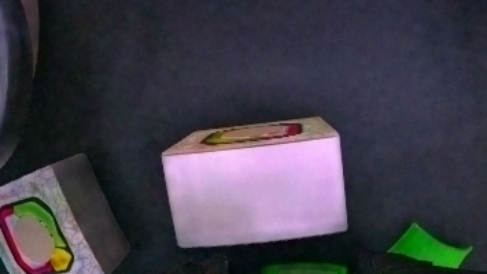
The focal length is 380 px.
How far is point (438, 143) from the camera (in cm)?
11.1
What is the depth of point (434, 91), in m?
0.111
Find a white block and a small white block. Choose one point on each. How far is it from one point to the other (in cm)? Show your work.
White block: pixel (34, 243), depth ≈ 9.0 cm
Small white block: pixel (259, 200), depth ≈ 7.4 cm
Gap across the image ≈ 7.1 cm
Depth gap = 9.0 − 7.4 = 1.6 cm
Total distance = √(gap across the image² + depth gap²) = √(7.1² + 1.6²) = 7.3 cm
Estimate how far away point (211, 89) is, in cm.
11.1
